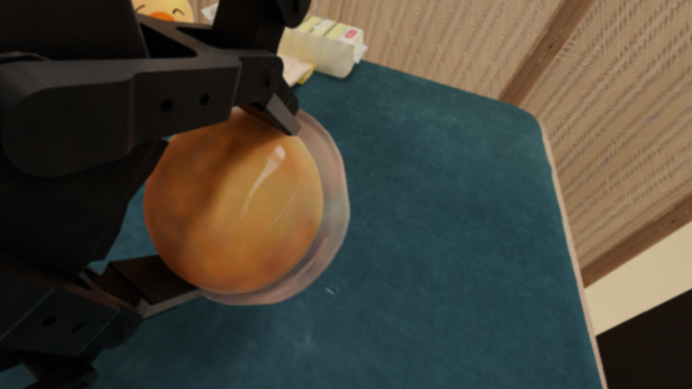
which of the point at column 6, row 357 and the point at column 346, row 305 does the camera see from farther away
Answer in a sentence.
Answer:
In terms of distance to the camera, between the point at column 6, row 357 and the point at column 346, row 305 the larger belongs to the point at column 346, row 305.
what's the real distance the point at column 346, row 305 to the point at column 402, row 131
Answer in a sentence.
Answer:
The estimated distance from the point at column 402, row 131 to the point at column 346, row 305 is 0.344 metres.
Tell me how far it is between the point at column 6, row 357 and the point at column 475, row 381. Answer in a sentence.
Answer:
The estimated distance from the point at column 475, row 381 to the point at column 6, row 357 is 0.300 metres.
the point at column 402, row 131 vs the point at column 475, row 381, which is further away
Answer in a sentence.
Answer:
Between the point at column 402, row 131 and the point at column 475, row 381, the one lying at greater depth is the point at column 402, row 131.
What's the depth of the point at column 111, row 347 in this frame? Answer in a sentence.
Answer:
In this image, the depth of the point at column 111, row 347 is roughly 0.077 metres.
So how far away from us is the point at column 638, row 328 in this picture? Answer in a sentence.
Answer:
By my estimate, the point at column 638, row 328 is 0.503 metres from the camera.
